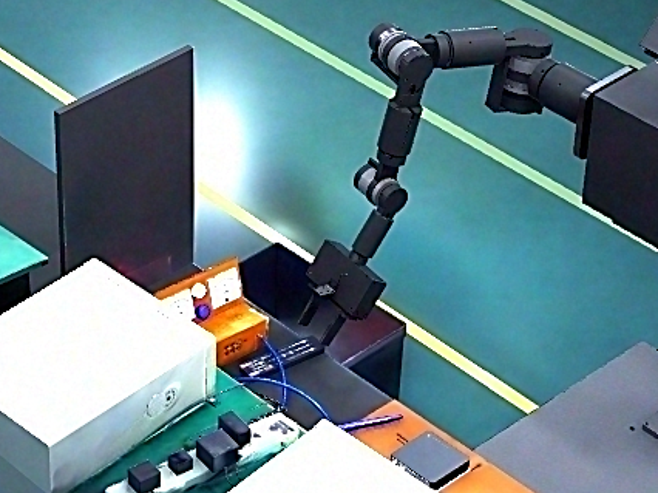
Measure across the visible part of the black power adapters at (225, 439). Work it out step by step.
Physical span ≈ 10.6 cm
Endpoints: (203, 463), (244, 421)
Span in the image = √((244 - 203)² + (463 - 421)²) = 59 px
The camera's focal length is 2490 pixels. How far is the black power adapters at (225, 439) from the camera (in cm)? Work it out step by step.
Distance = focal length · physical span / span in the image = 2490 · 10.6 / 59 = 447.4 cm
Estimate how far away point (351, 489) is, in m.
4.085
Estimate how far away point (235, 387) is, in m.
4.527
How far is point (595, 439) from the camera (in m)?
5.223
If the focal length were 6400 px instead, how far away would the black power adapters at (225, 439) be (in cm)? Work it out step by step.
Distance = focal length · physical span / span in the image = 6400 · 10.6 / 59 = 1149.8 cm
